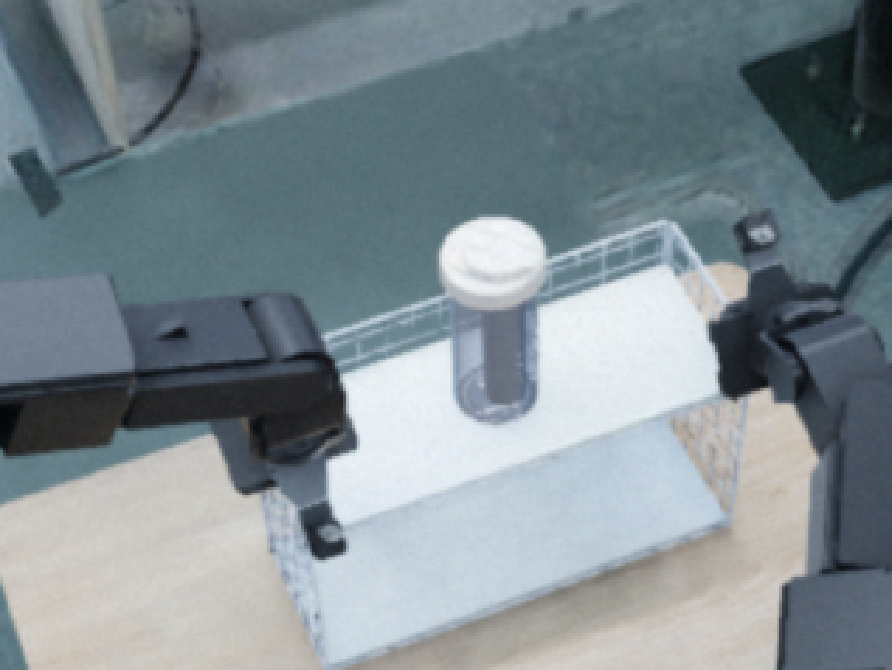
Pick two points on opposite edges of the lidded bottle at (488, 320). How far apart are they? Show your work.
Real size ≈ 7.0 cm
Endpoints: (450, 320), (539, 320)
Apparent size = 539 - 450 = 89 px
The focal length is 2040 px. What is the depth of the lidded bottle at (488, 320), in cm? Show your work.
Depth = focal length × real size / apparent size = 2040 × 7.0 / 89 = 160.4 cm
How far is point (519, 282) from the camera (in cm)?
155.9
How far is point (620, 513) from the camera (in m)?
1.873
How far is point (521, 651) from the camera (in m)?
1.819
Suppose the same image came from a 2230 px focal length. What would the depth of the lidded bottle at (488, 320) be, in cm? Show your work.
Depth = focal length × real size / apparent size = 2230 × 7.0 / 89 = 175.4 cm
